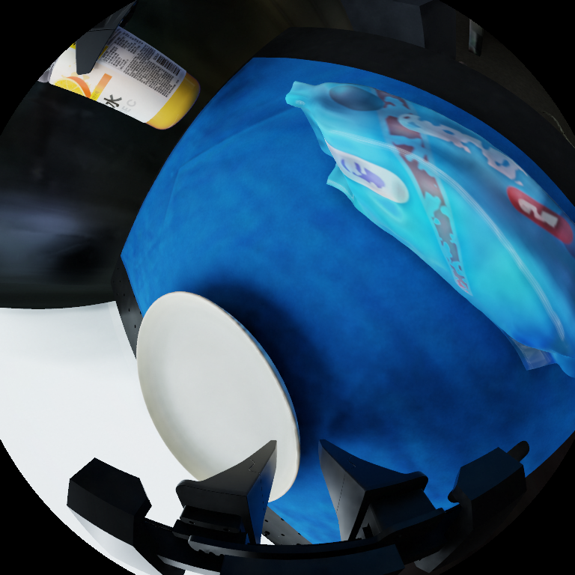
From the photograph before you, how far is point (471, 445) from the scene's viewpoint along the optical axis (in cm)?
8.3

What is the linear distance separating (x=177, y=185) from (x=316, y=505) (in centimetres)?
35.0

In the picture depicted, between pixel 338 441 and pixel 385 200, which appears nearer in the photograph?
pixel 385 200

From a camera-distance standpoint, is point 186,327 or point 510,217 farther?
point 186,327

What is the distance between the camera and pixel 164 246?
217 mm

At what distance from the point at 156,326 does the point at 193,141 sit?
0.695 feet

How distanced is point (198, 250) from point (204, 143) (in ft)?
0.405

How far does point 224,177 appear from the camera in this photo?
17.7 centimetres

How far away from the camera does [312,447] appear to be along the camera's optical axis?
0.134m

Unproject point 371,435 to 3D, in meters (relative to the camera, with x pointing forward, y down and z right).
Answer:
(0.116, 0.095, 0.054)

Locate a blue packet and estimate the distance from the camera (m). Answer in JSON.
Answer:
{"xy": [460, 173], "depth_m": 0.040}

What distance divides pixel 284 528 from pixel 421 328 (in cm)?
25.8

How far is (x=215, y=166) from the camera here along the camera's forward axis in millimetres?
184

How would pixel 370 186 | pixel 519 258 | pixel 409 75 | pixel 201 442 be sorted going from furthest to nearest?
pixel 201 442 > pixel 409 75 > pixel 370 186 > pixel 519 258

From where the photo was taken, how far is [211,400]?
0.581ft

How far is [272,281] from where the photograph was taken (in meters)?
0.151

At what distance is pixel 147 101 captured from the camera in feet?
0.358

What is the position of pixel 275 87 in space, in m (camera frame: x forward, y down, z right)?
(0.157, -0.194, -0.011)
